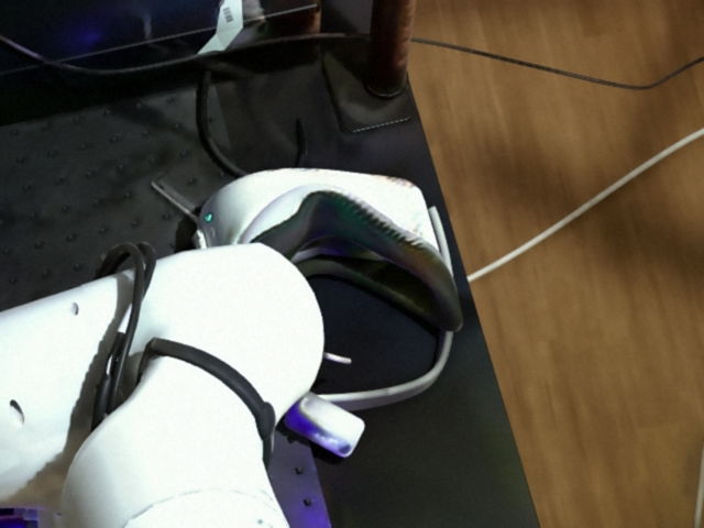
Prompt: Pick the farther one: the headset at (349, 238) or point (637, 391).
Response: Point (637, 391)

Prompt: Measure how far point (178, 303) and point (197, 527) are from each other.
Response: About 0.19 metres

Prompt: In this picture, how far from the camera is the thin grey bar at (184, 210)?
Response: About 1.74 metres

